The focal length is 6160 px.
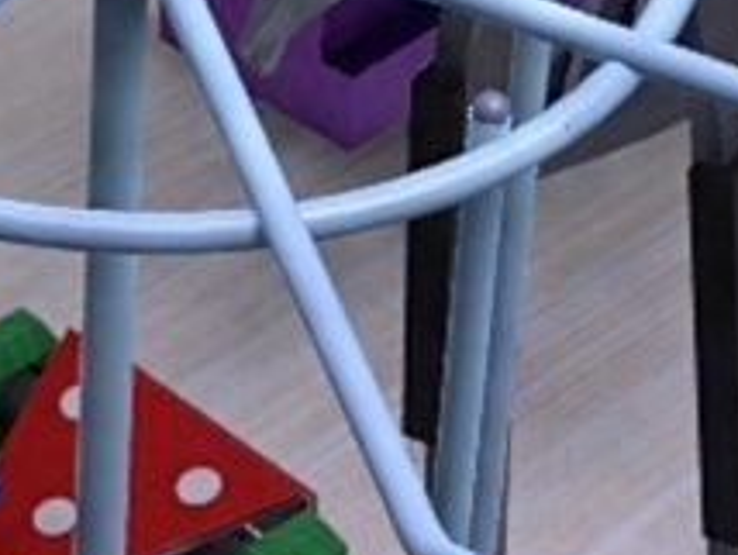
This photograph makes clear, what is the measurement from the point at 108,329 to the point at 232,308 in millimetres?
544

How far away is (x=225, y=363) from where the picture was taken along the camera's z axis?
1.110 meters

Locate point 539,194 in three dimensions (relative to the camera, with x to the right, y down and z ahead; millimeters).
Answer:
(32, -15, 1150)

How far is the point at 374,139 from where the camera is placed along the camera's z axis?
3.811ft

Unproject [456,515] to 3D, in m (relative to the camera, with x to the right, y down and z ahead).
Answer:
(0.008, 0.021, 0.546)

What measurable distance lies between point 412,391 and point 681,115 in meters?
0.321

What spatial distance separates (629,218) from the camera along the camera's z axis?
1.146 m

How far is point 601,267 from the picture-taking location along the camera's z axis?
113.4 cm

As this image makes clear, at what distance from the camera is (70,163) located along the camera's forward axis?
115.3 cm

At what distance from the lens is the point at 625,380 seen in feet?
3.641

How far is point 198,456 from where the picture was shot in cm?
99.6

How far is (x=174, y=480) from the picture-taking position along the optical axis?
3.260ft

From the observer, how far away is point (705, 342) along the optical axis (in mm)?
652

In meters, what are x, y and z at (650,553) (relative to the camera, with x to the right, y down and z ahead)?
(0.049, 0.048, 1.074)
